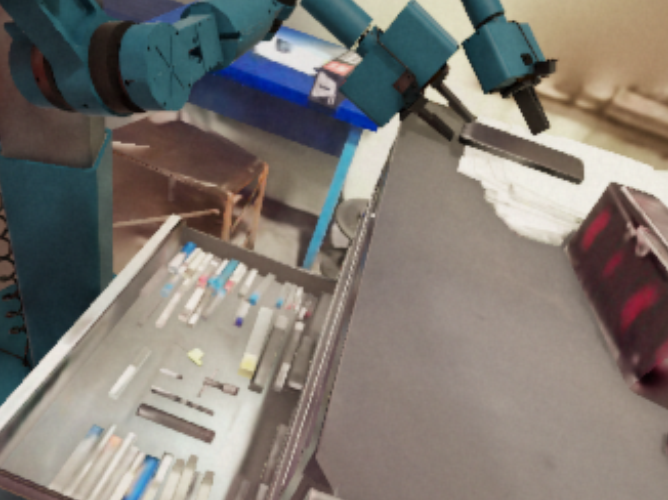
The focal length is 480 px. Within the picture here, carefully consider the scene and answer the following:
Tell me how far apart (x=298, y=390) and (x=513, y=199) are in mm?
474

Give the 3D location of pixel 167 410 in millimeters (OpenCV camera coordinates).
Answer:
(-268, 257, 744)

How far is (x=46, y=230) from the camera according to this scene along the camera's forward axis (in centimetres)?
75.5

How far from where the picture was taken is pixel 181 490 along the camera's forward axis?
2.124 feet

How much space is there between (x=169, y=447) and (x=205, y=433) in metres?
0.06

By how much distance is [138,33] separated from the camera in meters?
0.39

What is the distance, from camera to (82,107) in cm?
42.5

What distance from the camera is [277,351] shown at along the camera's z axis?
90.0cm

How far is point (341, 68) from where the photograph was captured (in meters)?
1.34

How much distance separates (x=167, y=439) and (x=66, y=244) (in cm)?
36.3

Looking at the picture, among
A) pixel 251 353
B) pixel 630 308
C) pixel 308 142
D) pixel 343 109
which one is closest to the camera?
pixel 630 308

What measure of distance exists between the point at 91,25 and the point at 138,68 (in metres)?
0.06

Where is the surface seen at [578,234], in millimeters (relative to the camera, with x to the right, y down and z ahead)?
(267, -16, 549)

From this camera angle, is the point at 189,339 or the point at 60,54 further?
the point at 189,339

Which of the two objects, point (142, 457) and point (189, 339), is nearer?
point (142, 457)

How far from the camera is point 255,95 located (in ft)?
5.48

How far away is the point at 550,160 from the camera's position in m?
0.67
